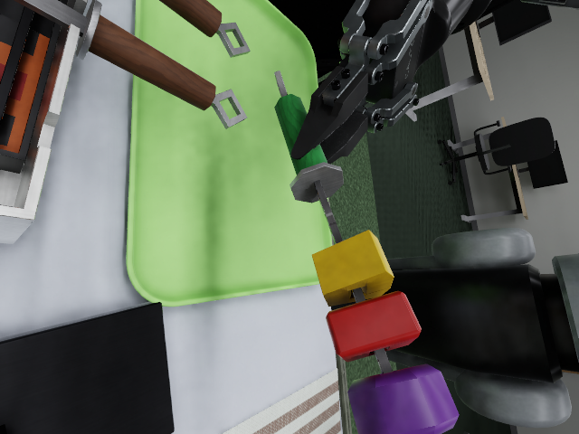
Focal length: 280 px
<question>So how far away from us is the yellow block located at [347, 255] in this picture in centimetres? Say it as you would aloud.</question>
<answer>eleven centimetres</answer>
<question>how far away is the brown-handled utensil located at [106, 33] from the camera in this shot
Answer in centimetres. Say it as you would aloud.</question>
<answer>fourteen centimetres</answer>
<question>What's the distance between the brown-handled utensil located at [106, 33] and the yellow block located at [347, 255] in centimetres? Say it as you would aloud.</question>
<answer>sixteen centimetres</answer>
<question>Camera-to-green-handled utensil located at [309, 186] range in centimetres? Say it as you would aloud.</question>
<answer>fifteen centimetres</answer>
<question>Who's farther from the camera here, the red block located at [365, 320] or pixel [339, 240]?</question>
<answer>pixel [339, 240]</answer>
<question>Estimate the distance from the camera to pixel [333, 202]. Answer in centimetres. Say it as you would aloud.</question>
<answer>one hundred sixty centimetres</answer>
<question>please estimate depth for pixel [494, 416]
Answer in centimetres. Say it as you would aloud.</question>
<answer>thirty-nine centimetres</answer>
